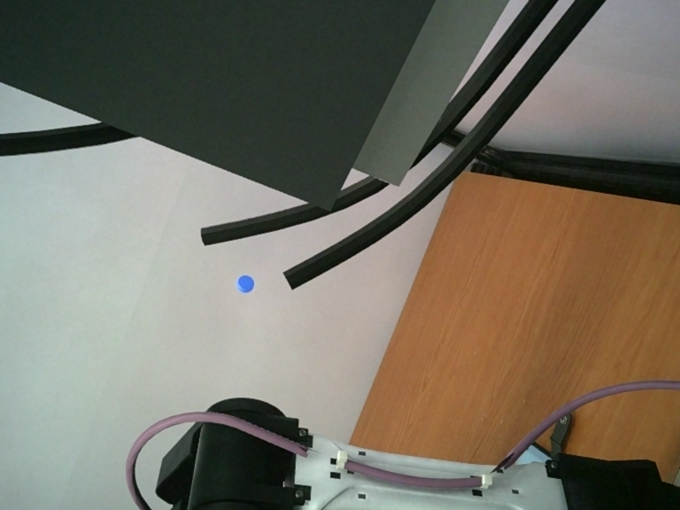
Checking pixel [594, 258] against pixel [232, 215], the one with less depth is pixel [594, 258].
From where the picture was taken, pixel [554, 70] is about 70.4 cm away.
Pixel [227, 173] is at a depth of 120.1 cm.
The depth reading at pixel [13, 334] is 116.2 cm.
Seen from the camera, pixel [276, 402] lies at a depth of 129.3 cm.
